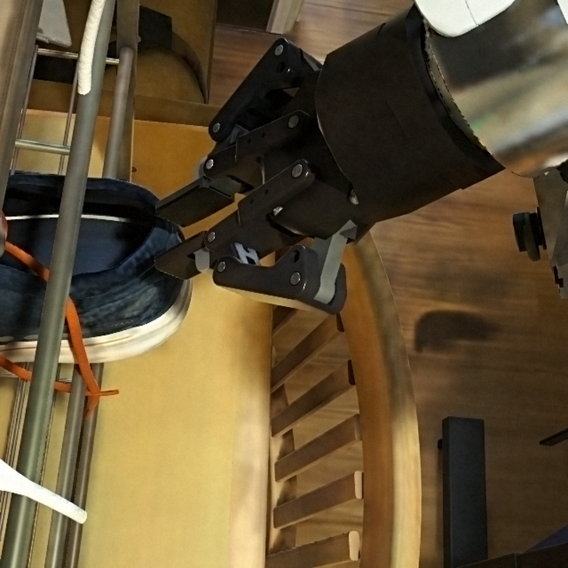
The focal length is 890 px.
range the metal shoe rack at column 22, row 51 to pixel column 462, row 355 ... 1.58 m.
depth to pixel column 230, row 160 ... 0.41 m.
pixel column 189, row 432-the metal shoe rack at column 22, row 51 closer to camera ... The metal shoe rack at column 22, row 51.
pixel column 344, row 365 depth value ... 0.80 m.
